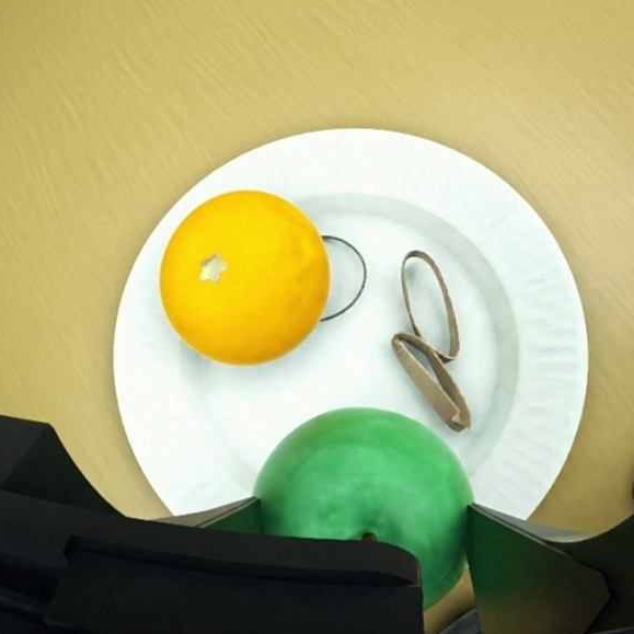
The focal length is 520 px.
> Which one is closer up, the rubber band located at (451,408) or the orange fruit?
The orange fruit
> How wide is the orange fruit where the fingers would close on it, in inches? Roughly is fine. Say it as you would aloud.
Three inches
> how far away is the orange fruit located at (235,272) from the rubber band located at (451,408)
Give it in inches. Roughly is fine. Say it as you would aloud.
Four inches
